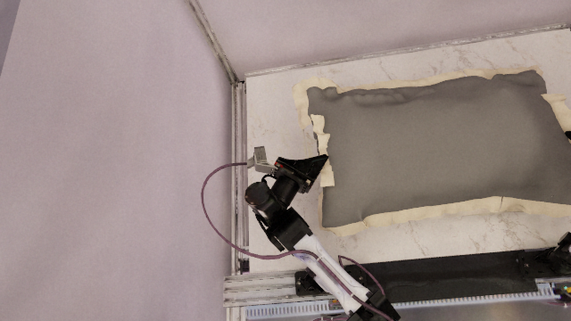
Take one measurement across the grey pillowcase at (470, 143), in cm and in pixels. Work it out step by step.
Actual size ~ 57.3 cm
Endpoints: (328, 156), (565, 135)
Size in the image = sqrt((565 - 328)**2 + (156 - 135)**2) = 238 px
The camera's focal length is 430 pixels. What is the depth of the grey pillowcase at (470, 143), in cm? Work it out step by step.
Distance = focal length * actual size / size in the image = 430 * 57.3 / 238 = 103.5 cm
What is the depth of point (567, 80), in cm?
135.9
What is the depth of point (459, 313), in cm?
115.9
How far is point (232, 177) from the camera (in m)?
1.481
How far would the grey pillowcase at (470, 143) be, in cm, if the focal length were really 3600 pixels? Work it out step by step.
Distance = focal length * actual size / size in the image = 3600 * 57.3 / 238 = 866.7 cm
